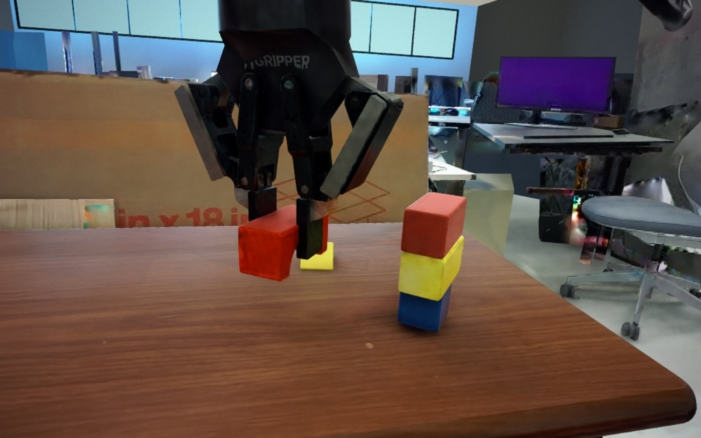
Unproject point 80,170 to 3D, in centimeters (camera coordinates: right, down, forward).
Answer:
(-29.8, -5.3, 50.2)

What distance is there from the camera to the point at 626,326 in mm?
1803

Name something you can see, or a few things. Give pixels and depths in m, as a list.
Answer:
- yellow block (440,272): 0.291 m
- red arch block (263,252): 0.259 m
- grey swivel chair (634,335): 1.777 m

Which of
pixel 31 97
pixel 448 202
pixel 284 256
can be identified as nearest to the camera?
pixel 284 256

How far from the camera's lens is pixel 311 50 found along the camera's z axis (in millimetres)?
237

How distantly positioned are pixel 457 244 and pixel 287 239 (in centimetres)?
12.7

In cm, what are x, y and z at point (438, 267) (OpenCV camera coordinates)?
(5.6, 3.1, 29.1)

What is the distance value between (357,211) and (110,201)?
0.28 meters

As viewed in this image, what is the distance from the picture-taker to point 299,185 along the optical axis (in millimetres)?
258

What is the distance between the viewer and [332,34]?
0.756ft

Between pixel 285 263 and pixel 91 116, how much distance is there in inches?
14.69

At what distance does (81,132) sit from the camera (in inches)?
19.70

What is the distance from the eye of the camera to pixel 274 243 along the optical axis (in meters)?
0.25

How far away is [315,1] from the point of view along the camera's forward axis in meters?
0.22

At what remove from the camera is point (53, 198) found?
0.50 m

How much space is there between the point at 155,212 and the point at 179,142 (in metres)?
0.09

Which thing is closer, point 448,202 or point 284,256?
point 284,256
